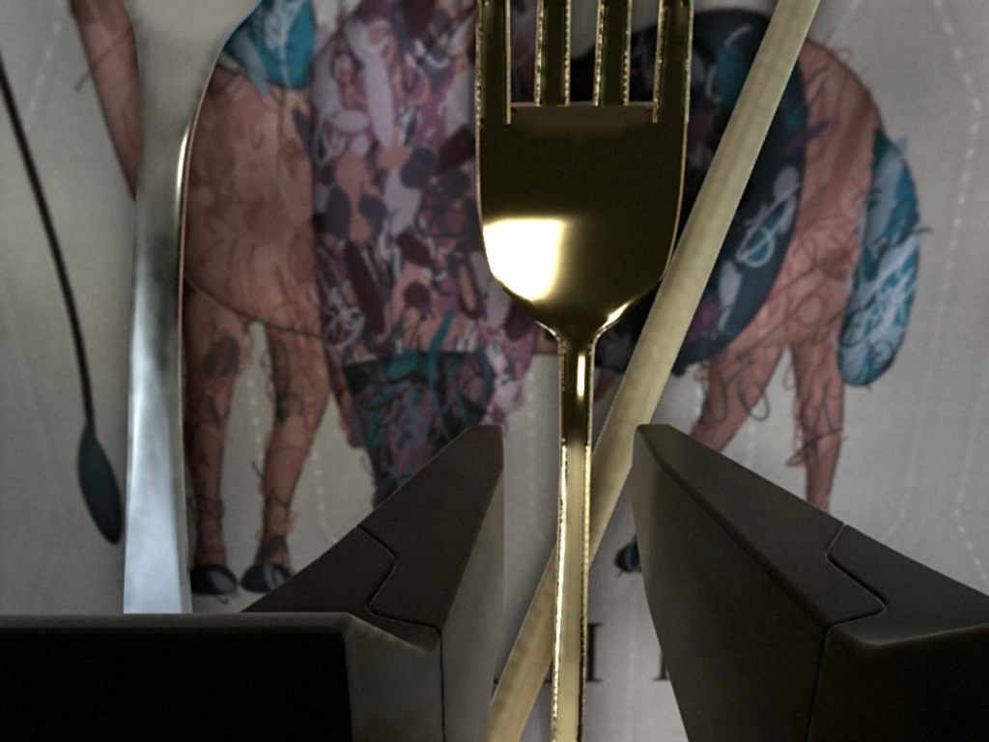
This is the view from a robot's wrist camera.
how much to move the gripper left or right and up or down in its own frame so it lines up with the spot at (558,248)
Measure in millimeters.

1 millimeter to the left, then 24 millimeters up.

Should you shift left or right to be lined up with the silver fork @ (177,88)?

Left.

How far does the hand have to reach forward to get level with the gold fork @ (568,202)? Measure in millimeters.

Approximately 14 millimeters.

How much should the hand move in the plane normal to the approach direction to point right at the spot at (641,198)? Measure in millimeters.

The gripper should go 10 millimeters right and 31 millimeters up.

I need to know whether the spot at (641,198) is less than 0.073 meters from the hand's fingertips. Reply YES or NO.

YES.

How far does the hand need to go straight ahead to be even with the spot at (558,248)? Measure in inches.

Approximately 0.5 inches.

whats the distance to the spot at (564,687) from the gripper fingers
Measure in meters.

Approximately 0.044 meters.

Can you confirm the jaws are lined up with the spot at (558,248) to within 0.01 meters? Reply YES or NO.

NO.

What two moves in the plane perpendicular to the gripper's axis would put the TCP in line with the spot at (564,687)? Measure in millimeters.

The alignment correction needed for the spot at (564,687) in the gripper frame is 2 millimeters right and 43 millimeters down.

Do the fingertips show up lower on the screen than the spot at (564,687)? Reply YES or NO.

NO.

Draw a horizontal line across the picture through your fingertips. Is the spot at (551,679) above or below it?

In the picture, the spot at (551,679) is below the fingertips.

